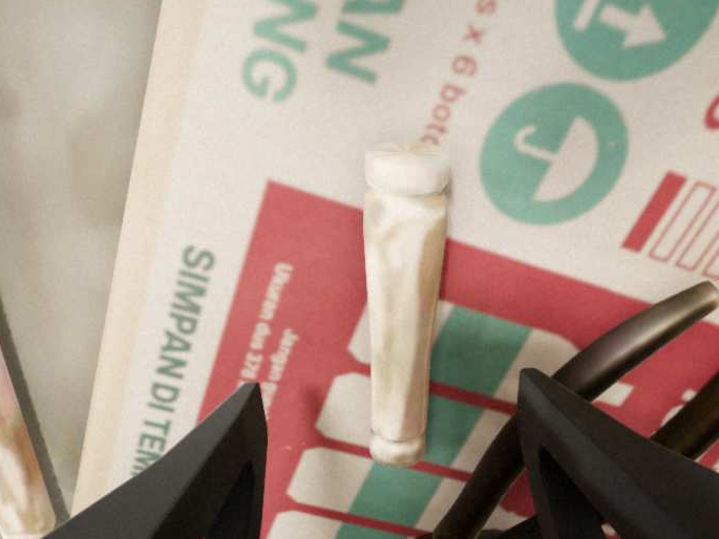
In this picture, how far from the camera is point (367, 474)? Answer in centimetres. -> 17.0
camera to point (315, 168) distance pls
Answer in centimetres. -> 12.4
Please report the distance between the lens and point (169, 103). Answer in centimetres. -> 11.7
i need the depth for point (510, 295)
Answer in centimetres. -> 14.1
Depth to point (470, 471), please. Answer in centimetres. -> 17.0
Find the distance between point (697, 178) and the camera. Answer in centimetres. -> 12.7
Compute the depth of point (548, 126) in camera coordinates. Answer in centimetres. -> 12.1
